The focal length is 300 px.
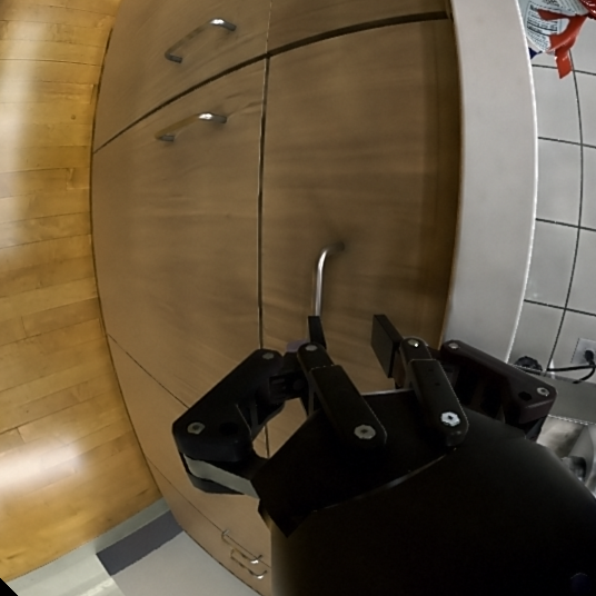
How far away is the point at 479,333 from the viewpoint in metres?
0.130

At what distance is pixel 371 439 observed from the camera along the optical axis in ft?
0.225

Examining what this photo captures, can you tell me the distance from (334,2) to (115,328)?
685mm

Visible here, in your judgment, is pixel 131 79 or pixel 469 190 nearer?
pixel 469 190

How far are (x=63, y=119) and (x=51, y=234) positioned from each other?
0.290 meters

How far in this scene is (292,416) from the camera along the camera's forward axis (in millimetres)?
276

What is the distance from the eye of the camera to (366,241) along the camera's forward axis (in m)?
0.189

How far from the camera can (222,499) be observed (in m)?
0.472

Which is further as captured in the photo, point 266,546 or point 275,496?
point 266,546

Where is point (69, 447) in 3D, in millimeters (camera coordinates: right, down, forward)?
(-701, 463, 647)

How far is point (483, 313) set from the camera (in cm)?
12.7

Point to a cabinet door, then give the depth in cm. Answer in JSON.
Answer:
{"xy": [201, 242], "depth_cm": 29.9}

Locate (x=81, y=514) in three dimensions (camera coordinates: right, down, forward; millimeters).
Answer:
(-767, 766, 660)

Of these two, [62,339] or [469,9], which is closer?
[469,9]

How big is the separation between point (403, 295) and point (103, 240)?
59.3 centimetres

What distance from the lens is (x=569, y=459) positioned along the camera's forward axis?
258mm

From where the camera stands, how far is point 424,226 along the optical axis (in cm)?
16.4

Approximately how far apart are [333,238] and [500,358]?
0.437 feet
